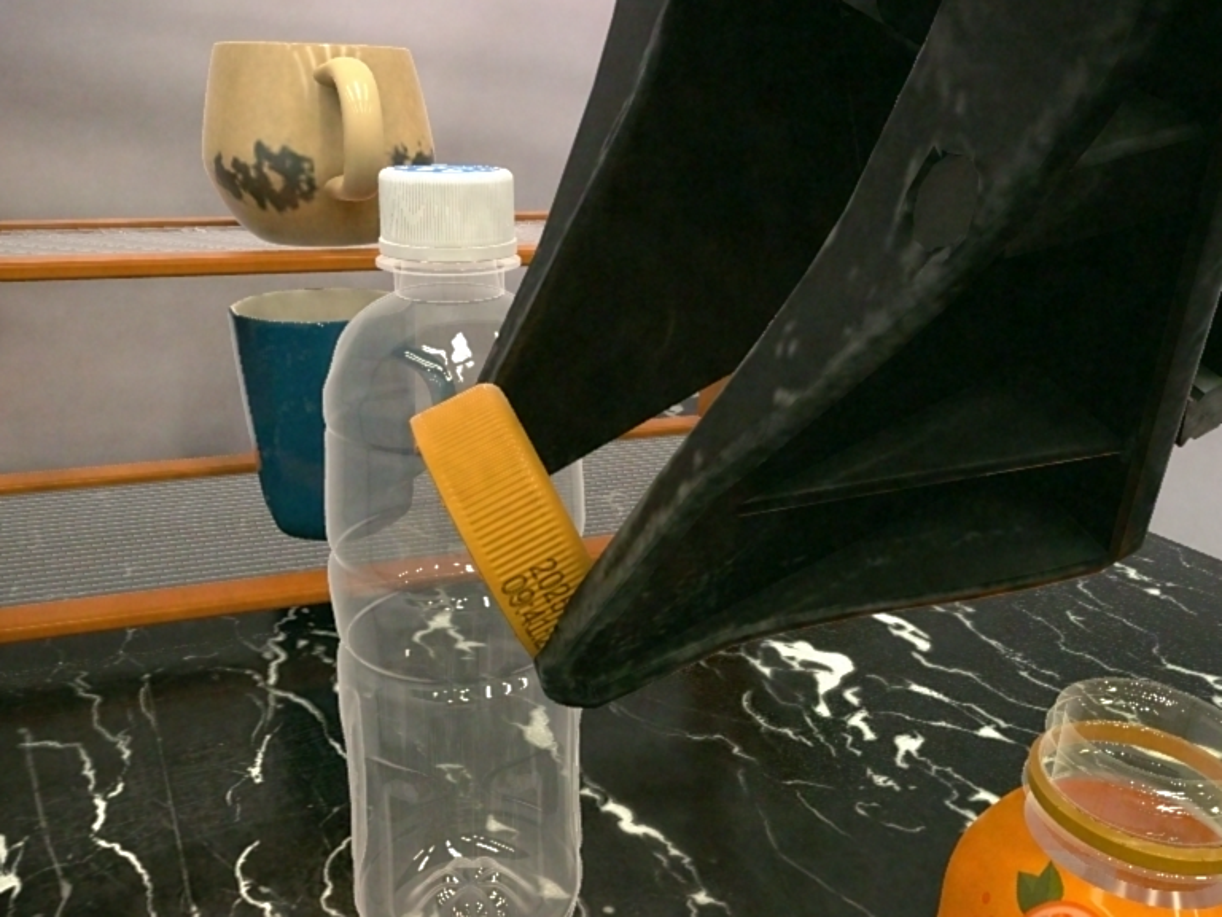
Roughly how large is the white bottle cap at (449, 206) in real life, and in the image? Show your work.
Physical span ≈ 2.9 cm
Opposite edges: (380, 206), (513, 206)
Span in the image = 513 − 380 = 133 px
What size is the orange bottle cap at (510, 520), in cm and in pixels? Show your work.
Physical span ≈ 3.3 cm
Opposite edges: (447, 399), (560, 614)
Span in the image = √((560 − 447)² + (614 − 399)²) = 243 px
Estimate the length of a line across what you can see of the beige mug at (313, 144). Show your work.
Physical span ≈ 10.1 cm
Opposite edges: (202, 144), (432, 144)
Span in the image = 432 − 202 = 230 px
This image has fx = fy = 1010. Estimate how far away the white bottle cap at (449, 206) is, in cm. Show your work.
Depth = focal length × physical span / span in the image = 1010 × 2.9 / 133 = 22.0 cm
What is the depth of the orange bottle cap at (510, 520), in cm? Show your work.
Depth = focal length × physical span / span in the image = 1010 × 3.3 / 243 = 13.7 cm
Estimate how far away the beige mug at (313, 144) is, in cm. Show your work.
Depth = focal length × physical span / span in the image = 1010 × 10.1 / 230 = 44.4 cm
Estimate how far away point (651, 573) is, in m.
0.121
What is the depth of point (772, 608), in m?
0.139
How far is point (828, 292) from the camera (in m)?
0.101
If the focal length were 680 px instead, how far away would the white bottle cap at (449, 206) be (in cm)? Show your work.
Depth = focal length × physical span / span in the image = 680 × 2.9 / 133 = 14.8 cm
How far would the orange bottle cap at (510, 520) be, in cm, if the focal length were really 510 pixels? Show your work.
Depth = focal length × physical span / span in the image = 510 × 3.3 / 243 = 6.9 cm
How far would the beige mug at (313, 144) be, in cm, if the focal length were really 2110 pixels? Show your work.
Depth = focal length × physical span / span in the image = 2110 × 10.1 / 230 = 92.7 cm
